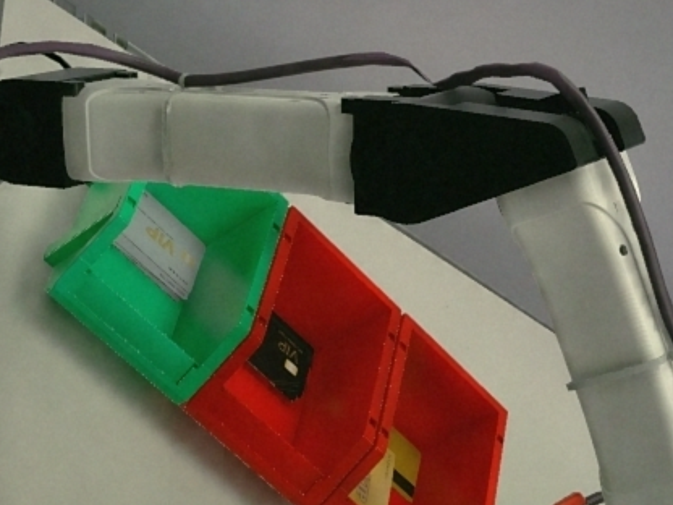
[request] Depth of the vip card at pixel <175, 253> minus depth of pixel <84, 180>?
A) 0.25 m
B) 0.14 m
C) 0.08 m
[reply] A
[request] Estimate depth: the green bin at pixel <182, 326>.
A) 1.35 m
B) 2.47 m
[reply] A
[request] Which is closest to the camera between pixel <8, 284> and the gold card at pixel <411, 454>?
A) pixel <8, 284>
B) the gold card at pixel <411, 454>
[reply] A
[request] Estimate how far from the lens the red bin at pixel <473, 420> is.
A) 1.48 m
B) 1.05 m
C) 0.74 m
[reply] A
